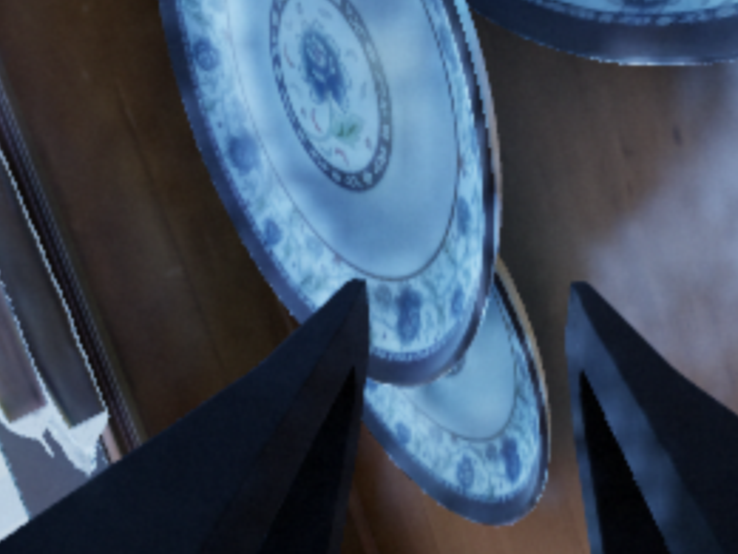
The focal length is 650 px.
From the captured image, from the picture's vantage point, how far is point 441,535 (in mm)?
328

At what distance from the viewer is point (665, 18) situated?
97 millimetres

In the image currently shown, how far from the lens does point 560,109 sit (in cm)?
14.8

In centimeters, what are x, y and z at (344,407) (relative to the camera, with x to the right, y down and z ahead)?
(-0.2, 1.8, 11.1)

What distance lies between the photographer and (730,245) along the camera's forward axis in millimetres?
127

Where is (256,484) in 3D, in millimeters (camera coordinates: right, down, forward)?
(-9, 18, 70)

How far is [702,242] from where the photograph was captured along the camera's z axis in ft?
0.435

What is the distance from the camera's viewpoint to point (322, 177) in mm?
221

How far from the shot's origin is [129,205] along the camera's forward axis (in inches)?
13.14

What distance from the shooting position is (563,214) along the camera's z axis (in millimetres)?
165

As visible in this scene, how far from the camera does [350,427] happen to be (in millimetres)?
111
